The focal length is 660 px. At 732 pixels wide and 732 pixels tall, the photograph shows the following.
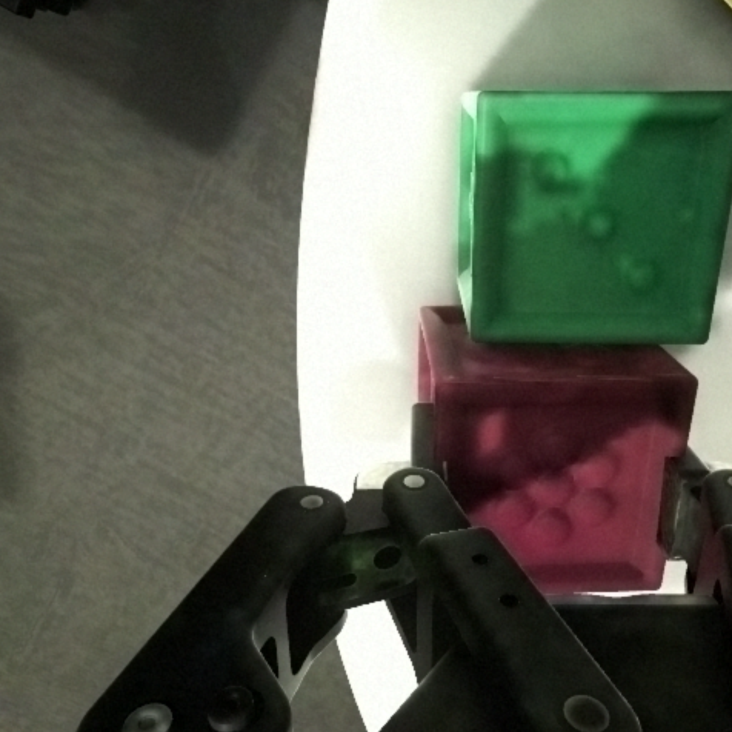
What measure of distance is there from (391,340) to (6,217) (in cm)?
94.5

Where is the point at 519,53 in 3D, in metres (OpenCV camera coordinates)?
(0.041, -0.085, 0.175)

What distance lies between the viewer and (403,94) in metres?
0.181

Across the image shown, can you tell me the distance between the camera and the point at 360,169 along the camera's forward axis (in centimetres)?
18.8

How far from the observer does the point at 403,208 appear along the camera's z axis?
19.1cm

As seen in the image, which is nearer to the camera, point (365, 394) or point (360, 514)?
point (360, 514)

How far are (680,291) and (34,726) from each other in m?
1.539

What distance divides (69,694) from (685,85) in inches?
57.19

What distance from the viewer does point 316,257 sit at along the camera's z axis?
7.81 inches

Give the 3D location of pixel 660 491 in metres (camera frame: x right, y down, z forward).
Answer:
(0.064, 0.027, 0.138)

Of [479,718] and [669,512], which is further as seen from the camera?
[669,512]

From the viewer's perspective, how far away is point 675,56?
17.2 centimetres

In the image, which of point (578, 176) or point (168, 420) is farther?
point (168, 420)

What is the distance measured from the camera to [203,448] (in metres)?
1.076

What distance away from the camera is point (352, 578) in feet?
0.391

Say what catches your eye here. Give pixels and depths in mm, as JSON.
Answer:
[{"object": "green block", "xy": [620, 174], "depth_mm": 135}]

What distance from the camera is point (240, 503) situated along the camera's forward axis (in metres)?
1.106

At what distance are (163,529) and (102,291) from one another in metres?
0.413
